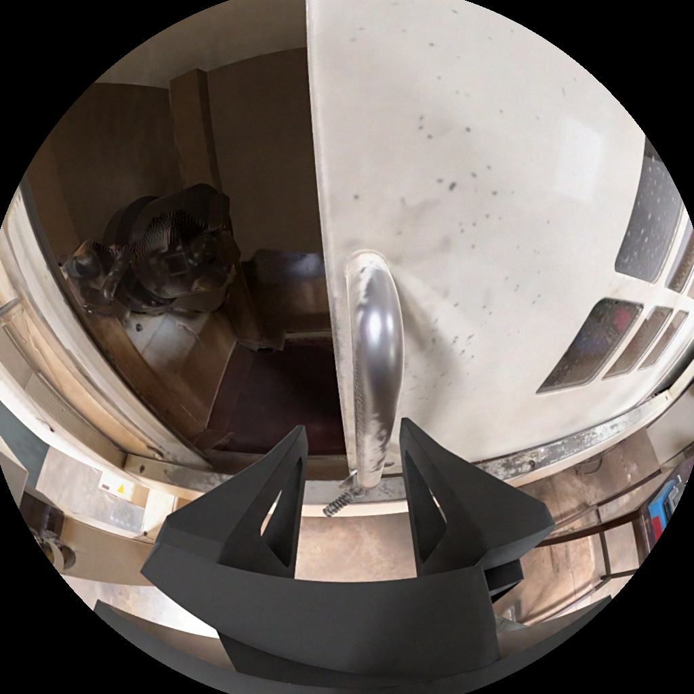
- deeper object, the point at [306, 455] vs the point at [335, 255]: the point at [306, 455]
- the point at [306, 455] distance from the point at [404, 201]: 4.4 inches
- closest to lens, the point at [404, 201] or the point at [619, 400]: the point at [404, 201]
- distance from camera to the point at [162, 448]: 10.0 inches
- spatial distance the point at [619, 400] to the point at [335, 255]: 17.5 inches
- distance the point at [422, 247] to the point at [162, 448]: 14.3 inches
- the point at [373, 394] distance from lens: 2.7 inches
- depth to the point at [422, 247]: 3.2 inches
